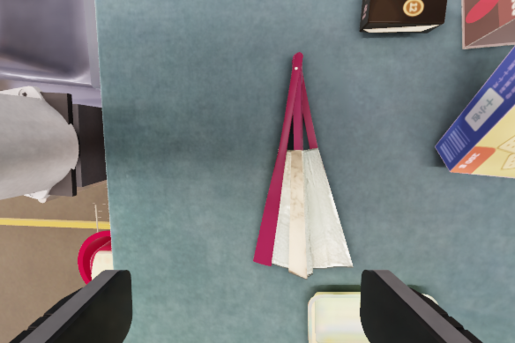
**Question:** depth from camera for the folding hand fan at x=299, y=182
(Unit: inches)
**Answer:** 12.4 inches

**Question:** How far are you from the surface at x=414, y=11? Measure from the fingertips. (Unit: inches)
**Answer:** 14.6 inches

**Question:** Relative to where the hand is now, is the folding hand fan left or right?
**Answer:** Right

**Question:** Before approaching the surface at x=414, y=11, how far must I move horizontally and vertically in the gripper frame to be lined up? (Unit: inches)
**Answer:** Right by 8.2 inches; up by 8.5 inches

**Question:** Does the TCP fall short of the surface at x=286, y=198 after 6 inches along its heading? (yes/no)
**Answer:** Yes

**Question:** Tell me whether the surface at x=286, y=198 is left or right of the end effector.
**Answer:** Right

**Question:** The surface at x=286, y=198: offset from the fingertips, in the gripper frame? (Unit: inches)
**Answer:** Right by 2.3 inches; down by 1.2 inches; forward by 10.0 inches

